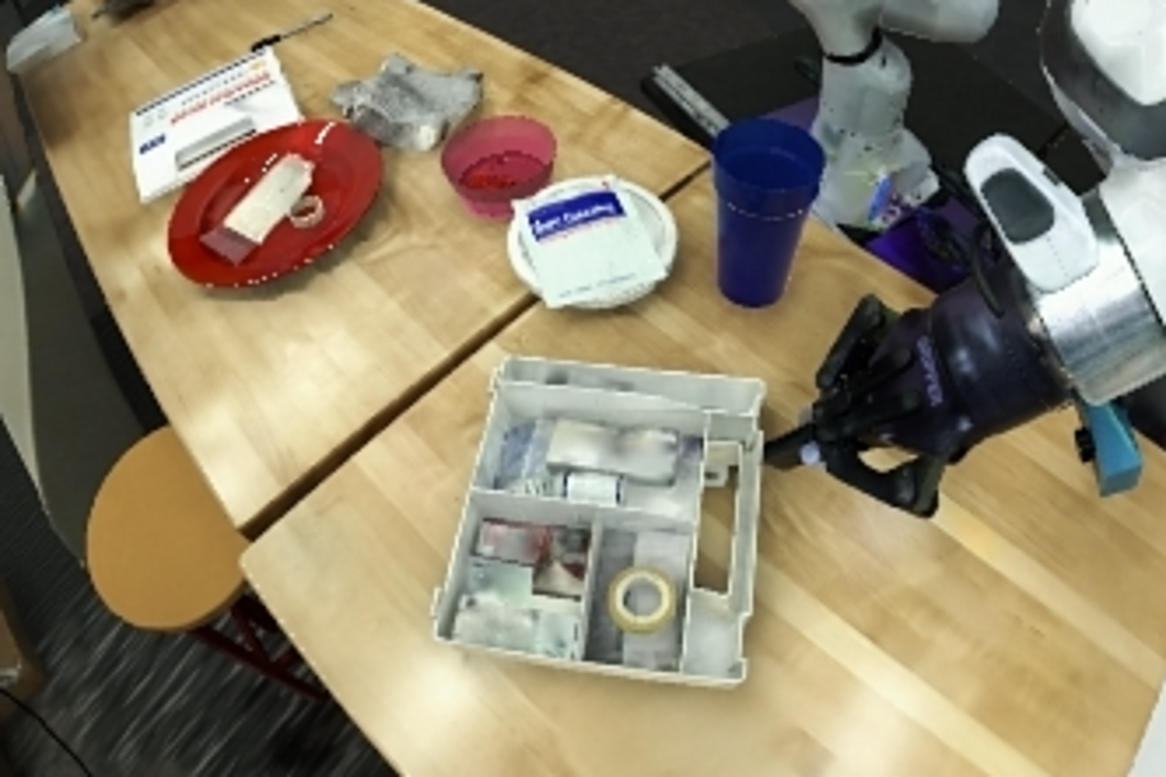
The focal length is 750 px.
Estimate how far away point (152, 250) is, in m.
0.730
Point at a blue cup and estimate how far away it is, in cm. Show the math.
Pixel: (747, 250)
Edges: (768, 119), (768, 303)
Size in the image = 303 - 119 = 184 px
Real size: about 15.7 cm
Distance = focal length * real size / size in the image = 750 * 15.7 / 184 = 64.0 cm
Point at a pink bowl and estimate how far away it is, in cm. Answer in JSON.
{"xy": [537, 141], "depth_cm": 75.0}
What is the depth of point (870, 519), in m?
0.529
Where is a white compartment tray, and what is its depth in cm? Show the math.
Pixel: (554, 400)
Edges: (466, 506), (756, 535)
Size in the image = sqrt((756 - 466)^2 + (535 - 506)^2) = 291 px
Real size: about 20.6 cm
Distance = focal length * real size / size in the image = 750 * 20.6 / 291 = 53.1 cm
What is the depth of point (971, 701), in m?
0.443
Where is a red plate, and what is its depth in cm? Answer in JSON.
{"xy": [208, 201], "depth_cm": 74.7}
